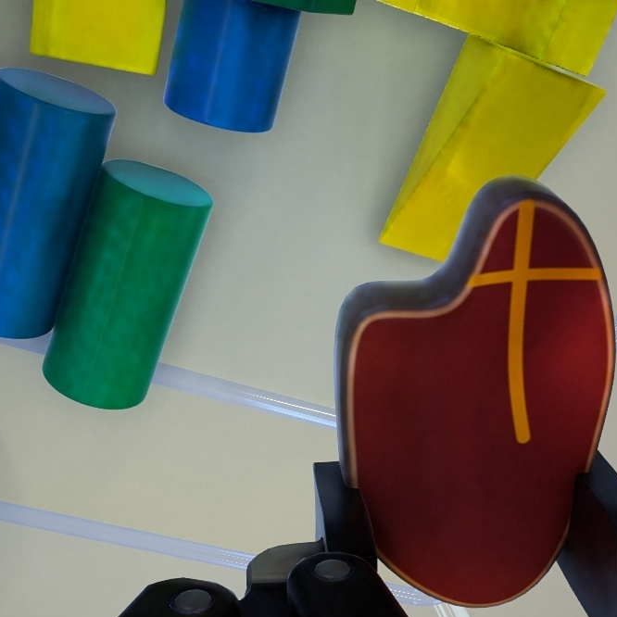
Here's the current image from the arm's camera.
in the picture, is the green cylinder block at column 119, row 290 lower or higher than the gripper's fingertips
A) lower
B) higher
B
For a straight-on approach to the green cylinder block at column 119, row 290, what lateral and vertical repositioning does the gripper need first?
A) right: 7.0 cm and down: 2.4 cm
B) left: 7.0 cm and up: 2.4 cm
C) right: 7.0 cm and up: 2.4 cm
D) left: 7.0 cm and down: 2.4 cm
B
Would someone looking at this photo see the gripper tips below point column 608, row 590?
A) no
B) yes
A
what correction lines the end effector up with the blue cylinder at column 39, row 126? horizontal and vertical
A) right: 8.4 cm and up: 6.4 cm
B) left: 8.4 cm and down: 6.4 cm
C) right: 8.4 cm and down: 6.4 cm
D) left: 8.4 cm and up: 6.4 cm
D
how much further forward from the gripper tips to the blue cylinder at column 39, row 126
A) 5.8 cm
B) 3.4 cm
A
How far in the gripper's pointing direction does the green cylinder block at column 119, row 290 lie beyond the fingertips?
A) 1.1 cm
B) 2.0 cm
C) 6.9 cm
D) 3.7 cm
C
